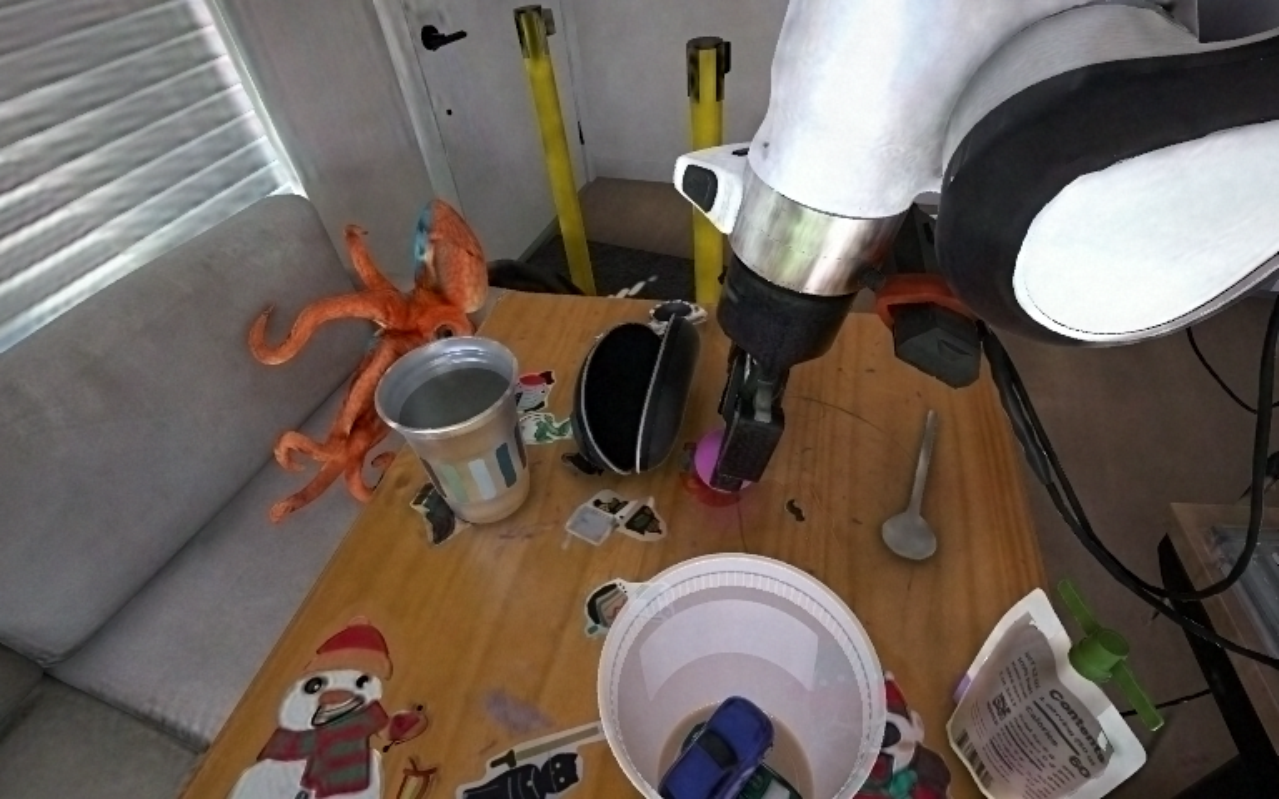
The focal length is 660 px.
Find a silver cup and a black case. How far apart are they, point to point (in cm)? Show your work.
Silver cup: at (457, 438), depth ≈ 43.1 cm
Black case: at (633, 401), depth ≈ 59.0 cm
Gap in the image plane ≈ 11.6 cm
Depth gap = 59.0 - 43.1 = 15.9 cm
Total distance = sqrt(gap in the image plane^2 + depth gap^2) = sqrt(11.6^2 + 15.9^2) = 19.7 cm
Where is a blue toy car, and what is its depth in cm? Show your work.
Location: (736, 739)
Edge pixels: (694, 739), (747, 782)
Span in pixels = sqrt((747 - 694)^2 + (782 - 739)^2) = 68 px
Actual span ≈ 3.3 cm
Distance = focal length * actual span / span in pixels = 660 * 3.3 / 68 = 32.0 cm
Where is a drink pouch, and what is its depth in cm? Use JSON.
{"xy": [1083, 749], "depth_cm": 29.4}
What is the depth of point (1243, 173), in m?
0.184
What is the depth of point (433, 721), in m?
0.407
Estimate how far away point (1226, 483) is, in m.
1.574
